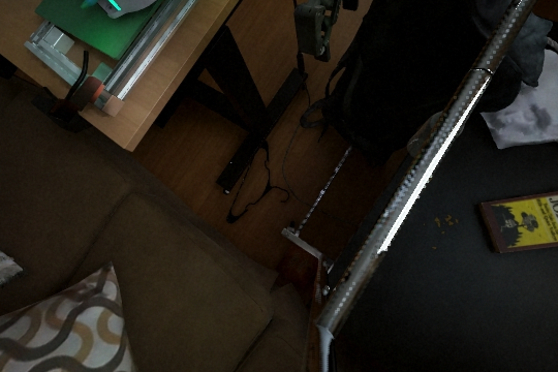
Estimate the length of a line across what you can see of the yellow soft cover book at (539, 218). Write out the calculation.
Real size: about 11.0 cm
Edge pixels: (536, 194), (544, 247)
Size in pixels = sqrt((544 - 536)^2 + (247 - 194)^2) = 54 px
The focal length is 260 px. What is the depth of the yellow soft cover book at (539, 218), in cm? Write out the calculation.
Depth = focal length * real size / size in pixels = 260 * 11.0 / 54 = 53.0 cm
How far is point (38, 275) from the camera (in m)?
0.80
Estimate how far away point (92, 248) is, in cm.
80.9
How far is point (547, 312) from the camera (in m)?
0.52
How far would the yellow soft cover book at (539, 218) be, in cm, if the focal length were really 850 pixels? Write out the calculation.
Depth = focal length * real size / size in pixels = 850 * 11.0 / 54 = 173.1 cm
